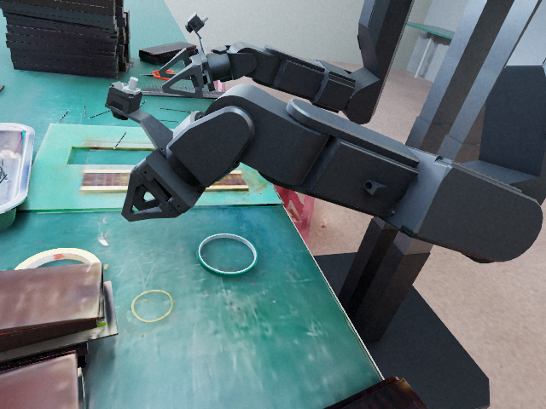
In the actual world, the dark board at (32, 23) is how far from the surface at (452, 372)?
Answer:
The distance is about 57.6 in.
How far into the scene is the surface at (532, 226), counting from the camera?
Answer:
Somewhere near 16.0 in.
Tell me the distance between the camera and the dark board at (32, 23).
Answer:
Depth: 34.7 in.
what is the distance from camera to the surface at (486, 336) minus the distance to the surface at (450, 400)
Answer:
21.6 in more distance.
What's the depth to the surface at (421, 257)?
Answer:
34.4 in, roughly.
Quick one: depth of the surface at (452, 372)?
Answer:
Around 40.3 in.
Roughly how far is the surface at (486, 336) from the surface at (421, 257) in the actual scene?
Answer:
~36.1 in
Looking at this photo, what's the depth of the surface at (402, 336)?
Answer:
Maybe 43.2 in.
